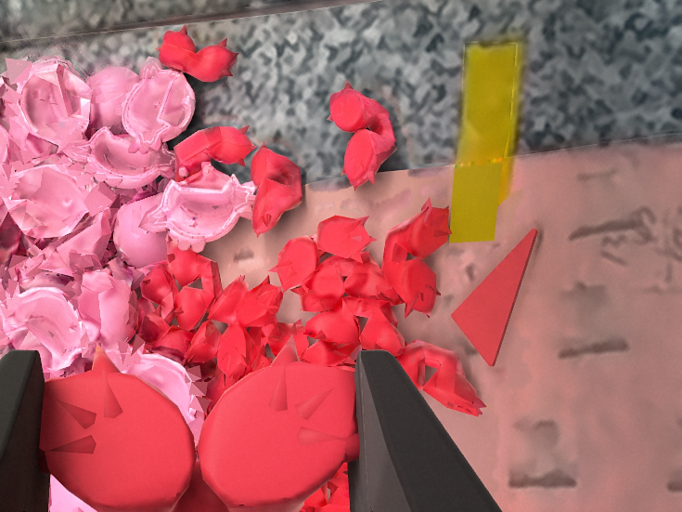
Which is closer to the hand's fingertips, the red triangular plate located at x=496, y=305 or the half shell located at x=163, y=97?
red triangular plate
